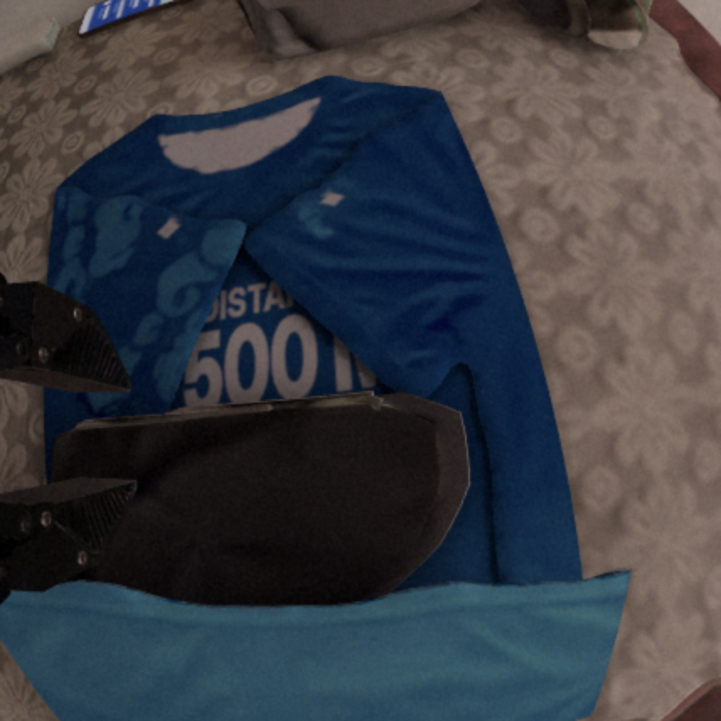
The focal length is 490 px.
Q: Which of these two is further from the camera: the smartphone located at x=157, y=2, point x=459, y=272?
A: the smartphone located at x=157, y=2
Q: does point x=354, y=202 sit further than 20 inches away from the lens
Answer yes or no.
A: no
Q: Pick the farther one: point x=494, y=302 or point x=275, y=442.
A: point x=494, y=302
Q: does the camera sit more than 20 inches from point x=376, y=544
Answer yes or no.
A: no
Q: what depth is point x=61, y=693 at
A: 8.5 inches
